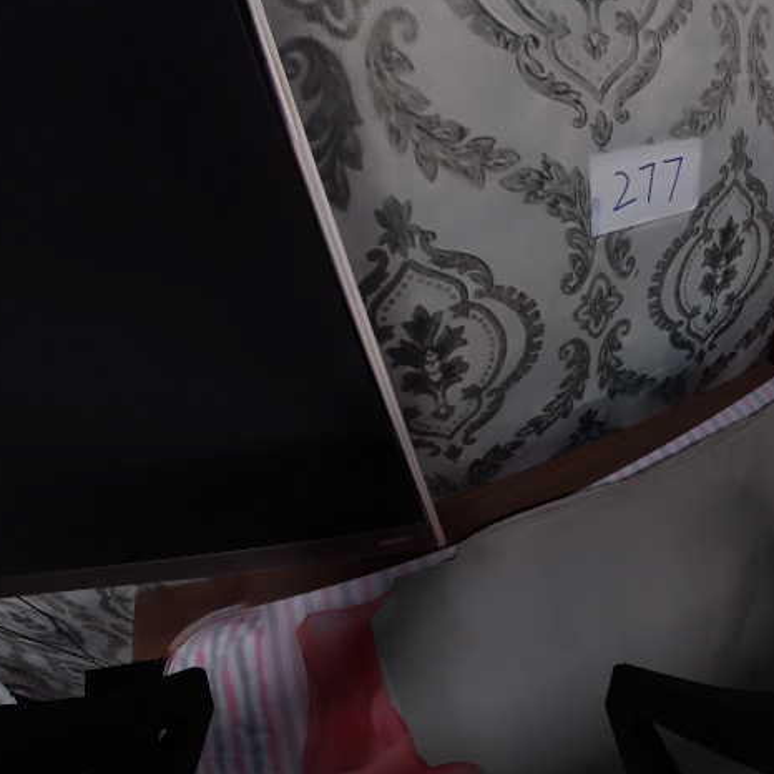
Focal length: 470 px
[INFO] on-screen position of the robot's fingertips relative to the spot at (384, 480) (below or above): below
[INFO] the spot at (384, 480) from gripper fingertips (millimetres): 216
